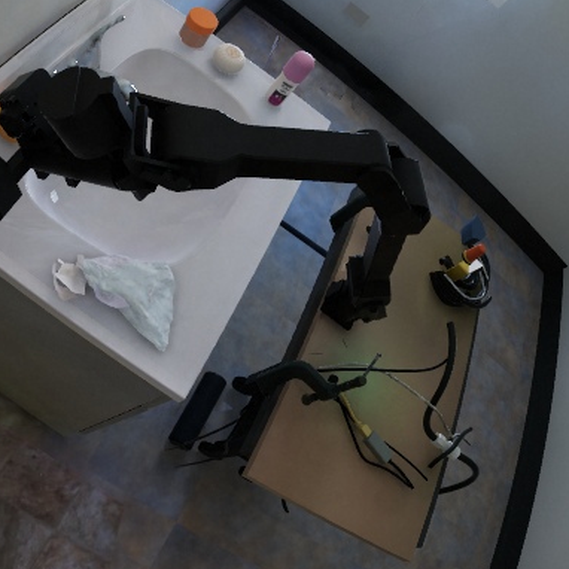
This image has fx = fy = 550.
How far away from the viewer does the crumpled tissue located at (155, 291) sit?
About 0.697m
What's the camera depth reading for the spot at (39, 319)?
About 0.715m
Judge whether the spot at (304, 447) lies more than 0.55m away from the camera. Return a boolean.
True
